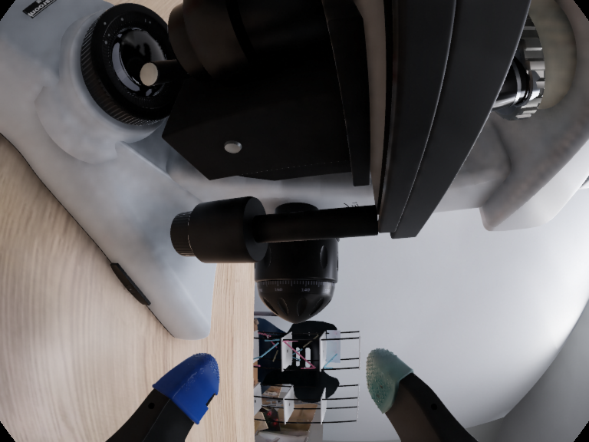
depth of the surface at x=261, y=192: 14.0 centimetres.
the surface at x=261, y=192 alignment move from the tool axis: 1.8 centimetres left; 5.4 centimetres up.
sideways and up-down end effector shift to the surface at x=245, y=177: 2.6 centimetres left; 6.4 centimetres up.
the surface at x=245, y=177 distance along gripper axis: 6.5 centimetres.
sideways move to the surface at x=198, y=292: 7.6 centimetres left.
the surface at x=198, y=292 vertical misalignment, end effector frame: 2.9 centimetres down.
